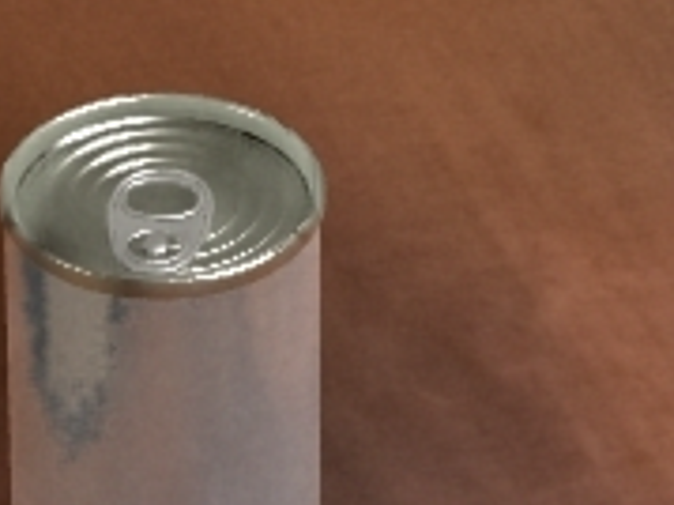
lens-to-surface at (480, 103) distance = 1.44 m
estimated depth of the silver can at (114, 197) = 1.27 m
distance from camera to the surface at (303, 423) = 1.28 m
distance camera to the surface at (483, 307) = 1.39 m
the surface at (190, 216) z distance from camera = 1.26 m
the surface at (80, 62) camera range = 1.45 m
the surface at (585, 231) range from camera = 1.41 m
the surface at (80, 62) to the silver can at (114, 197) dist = 0.19 m
